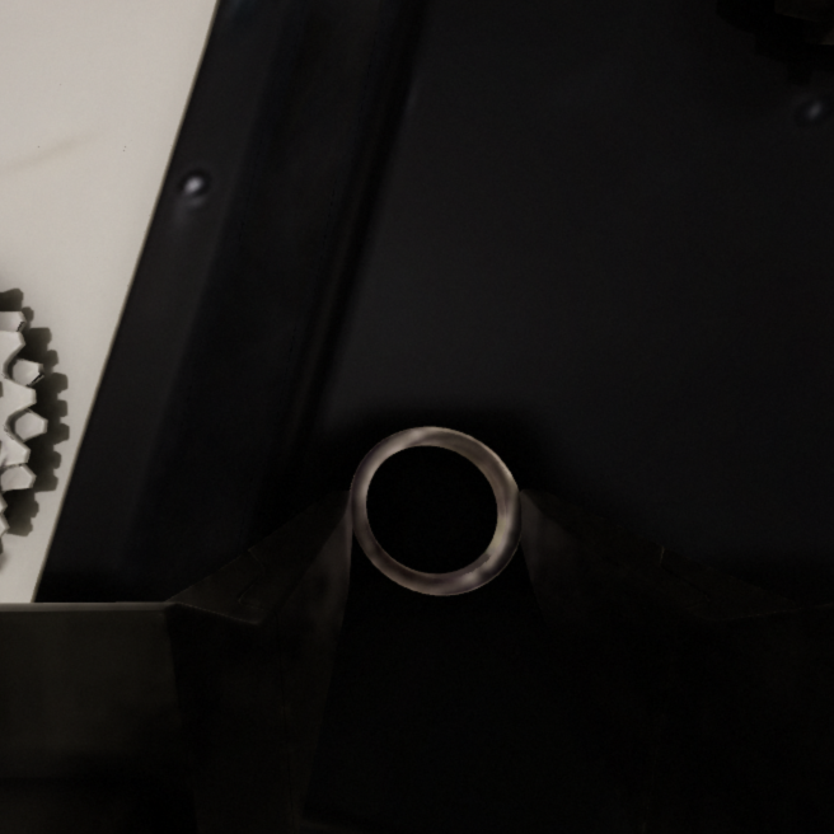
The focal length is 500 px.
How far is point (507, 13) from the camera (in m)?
0.13
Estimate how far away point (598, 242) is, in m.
0.13
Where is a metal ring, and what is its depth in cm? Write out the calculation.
Pixel: (491, 570)
Edge pixels: (435, 427), (435, 594)
Span in the image = 594 - 427 = 167 px
Physical span ≈ 3.5 cm
Depth = focal length × physical span / span in the image = 500 × 3.5 / 167 = 10.5 cm
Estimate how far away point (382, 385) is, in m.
0.12
